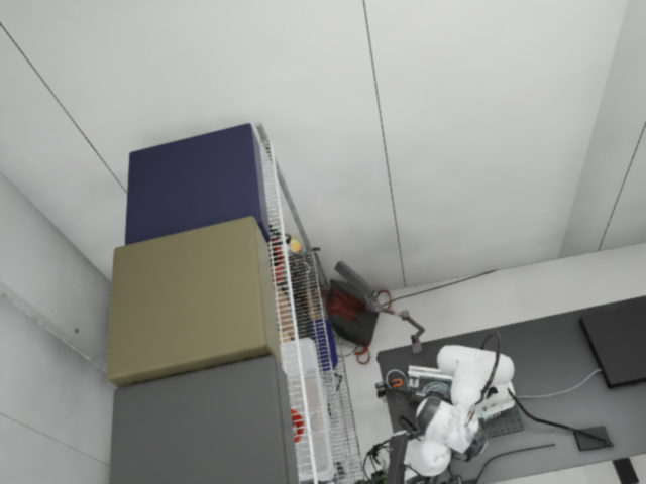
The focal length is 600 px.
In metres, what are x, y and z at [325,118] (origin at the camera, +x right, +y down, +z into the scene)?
(0.010, -0.487, 2.363)

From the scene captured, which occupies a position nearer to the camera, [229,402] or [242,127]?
[229,402]

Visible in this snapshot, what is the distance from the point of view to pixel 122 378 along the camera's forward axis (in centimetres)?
166.2

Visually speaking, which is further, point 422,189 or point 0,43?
point 422,189

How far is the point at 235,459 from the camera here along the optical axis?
1.51 metres

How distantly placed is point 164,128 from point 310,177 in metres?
0.67

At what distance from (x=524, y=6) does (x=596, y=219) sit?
1.54m

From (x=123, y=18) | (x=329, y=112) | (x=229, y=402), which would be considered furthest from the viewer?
(x=329, y=112)

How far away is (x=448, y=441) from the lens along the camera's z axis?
175.7cm

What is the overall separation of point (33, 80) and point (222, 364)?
3.966 feet

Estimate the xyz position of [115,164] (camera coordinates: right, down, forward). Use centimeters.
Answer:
(-84.6, -31.5, 244.5)

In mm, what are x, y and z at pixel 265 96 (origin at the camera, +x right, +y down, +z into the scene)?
(-213, -544, 2235)

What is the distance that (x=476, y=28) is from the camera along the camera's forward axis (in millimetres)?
2090

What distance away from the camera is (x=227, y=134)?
2169mm

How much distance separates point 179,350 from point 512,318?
223.3 centimetres

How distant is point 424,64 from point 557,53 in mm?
503

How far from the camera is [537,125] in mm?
2534

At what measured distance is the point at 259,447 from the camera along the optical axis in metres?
1.51

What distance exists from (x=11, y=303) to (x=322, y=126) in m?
1.40

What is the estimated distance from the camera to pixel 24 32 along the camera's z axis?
1.91 metres

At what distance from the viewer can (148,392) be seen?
5.420 feet

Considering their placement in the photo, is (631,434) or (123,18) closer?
(123,18)

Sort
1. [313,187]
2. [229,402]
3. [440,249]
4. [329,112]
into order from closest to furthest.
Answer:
1. [229,402]
2. [329,112]
3. [313,187]
4. [440,249]
